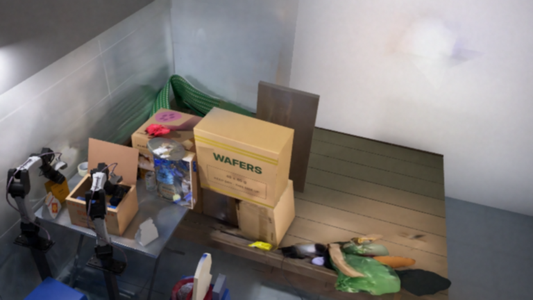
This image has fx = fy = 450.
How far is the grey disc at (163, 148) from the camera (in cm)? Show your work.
True size ~ 23.8 cm
Edge pixels: (146, 145), (185, 152)
Apparent size = sqrt((185 - 146)**2 + (152 - 145)**2) = 40 px
Distance from the camera = focal length * true size / apparent size = 450 * 23.8 / 40 = 267.8 cm
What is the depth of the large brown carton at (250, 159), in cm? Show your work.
True size ~ 56.0 cm
Edge pixels: (195, 144), (289, 171)
Apparent size = sqrt((289 - 195)**2 + (171 - 144)**2) = 98 px
Distance from the camera = focal length * true size / apparent size = 450 * 56.0 / 98 = 257.1 cm
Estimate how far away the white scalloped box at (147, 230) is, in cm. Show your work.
True size ~ 13.8 cm
Edge pixels: (135, 239), (155, 226)
Apparent size = sqrt((155 - 135)**2 + (239 - 226)**2) = 24 px
Distance from the camera = focal length * true size / apparent size = 450 * 13.8 / 24 = 258.8 cm
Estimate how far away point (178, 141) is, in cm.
276.3
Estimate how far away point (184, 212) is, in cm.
277.3
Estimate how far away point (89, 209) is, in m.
2.181
